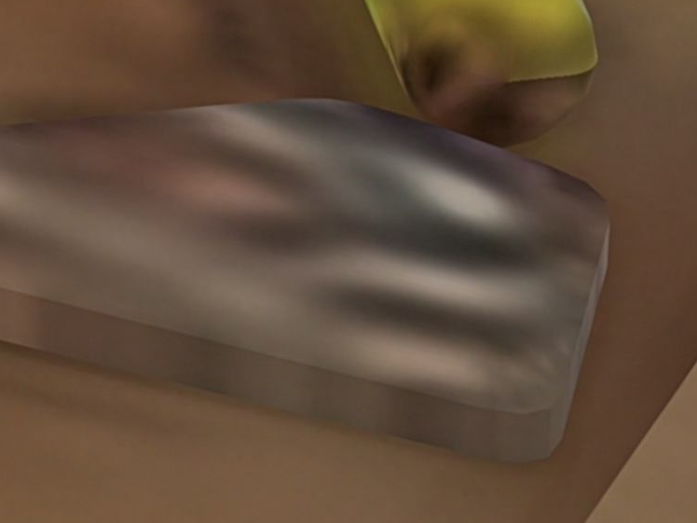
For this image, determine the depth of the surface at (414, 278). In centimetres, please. 55
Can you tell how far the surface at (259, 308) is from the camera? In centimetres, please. 54
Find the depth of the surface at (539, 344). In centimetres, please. 54
